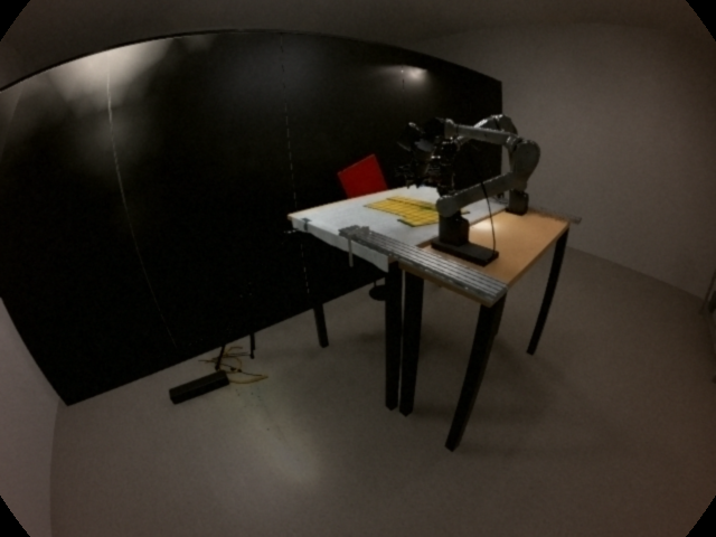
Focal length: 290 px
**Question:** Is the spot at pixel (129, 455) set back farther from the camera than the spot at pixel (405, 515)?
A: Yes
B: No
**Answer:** A: Yes

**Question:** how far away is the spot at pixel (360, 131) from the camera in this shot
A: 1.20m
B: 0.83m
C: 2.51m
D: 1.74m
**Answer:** D: 1.74m

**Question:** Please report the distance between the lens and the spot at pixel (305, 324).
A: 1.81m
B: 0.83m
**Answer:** A: 1.81m

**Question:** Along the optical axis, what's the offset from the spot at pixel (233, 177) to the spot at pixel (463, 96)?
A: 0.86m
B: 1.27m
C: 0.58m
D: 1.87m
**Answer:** A: 0.86m

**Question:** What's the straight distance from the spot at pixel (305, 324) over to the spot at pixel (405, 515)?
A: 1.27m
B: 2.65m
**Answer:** A: 1.27m

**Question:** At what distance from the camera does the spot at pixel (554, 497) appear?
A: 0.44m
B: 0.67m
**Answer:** B: 0.67m

